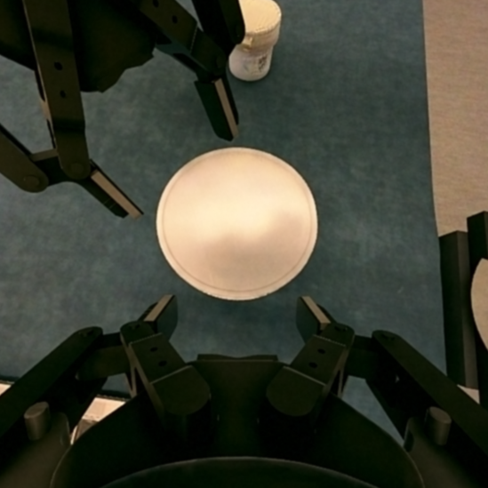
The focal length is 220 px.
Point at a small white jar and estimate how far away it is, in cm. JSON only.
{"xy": [258, 63], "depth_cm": 23.9}
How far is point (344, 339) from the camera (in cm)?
9.5
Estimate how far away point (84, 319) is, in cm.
19.4
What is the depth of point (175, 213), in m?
0.139
